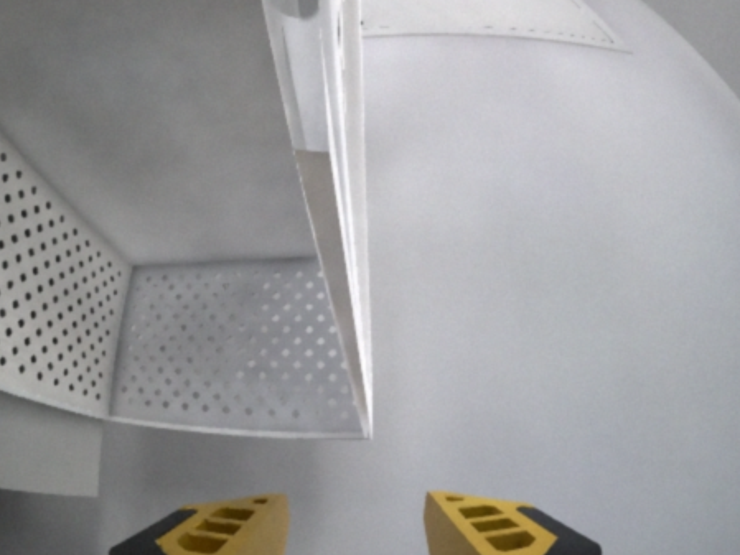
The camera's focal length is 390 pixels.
The z-distance from the camera to the white perforated basket at (175, 69) is 7.9 inches.
The spot at (94, 430) lies at roughly 13.8 inches from the camera.
Given the spot at (30, 340) and the spot at (86, 274), the farther one from the lens is the spot at (86, 274).
The camera is separated from the spot at (234, 219) by 14.4 inches.
The spot at (287, 236) and the white perforated basket at (175, 69) are 8.6 inches apart.
In the depth comparison of the spot at (104, 145) and the spot at (287, 236), the closer one is the spot at (104, 145).
